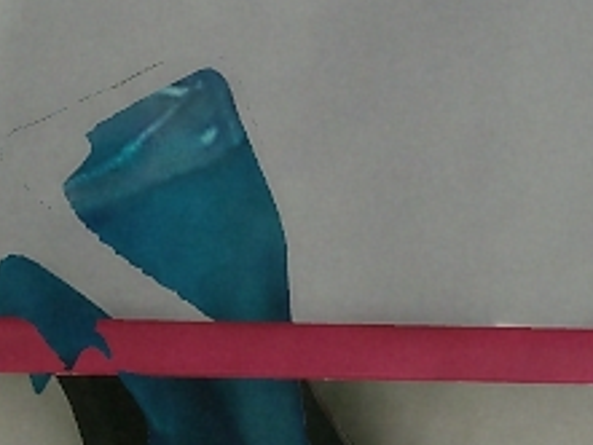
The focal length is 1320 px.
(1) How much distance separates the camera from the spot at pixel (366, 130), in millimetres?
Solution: It's roughly 139 millimetres from the lens.
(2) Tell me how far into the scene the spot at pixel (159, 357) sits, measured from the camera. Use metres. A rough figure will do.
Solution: 0.14 metres or so.
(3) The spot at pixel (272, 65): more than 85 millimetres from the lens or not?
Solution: Yes
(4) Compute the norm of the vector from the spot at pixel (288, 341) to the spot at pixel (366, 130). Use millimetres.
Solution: Roughly 24 millimetres in a straight line.
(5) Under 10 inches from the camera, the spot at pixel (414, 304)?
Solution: Yes
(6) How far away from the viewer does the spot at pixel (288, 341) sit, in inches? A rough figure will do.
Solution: About 5 inches from the camera.
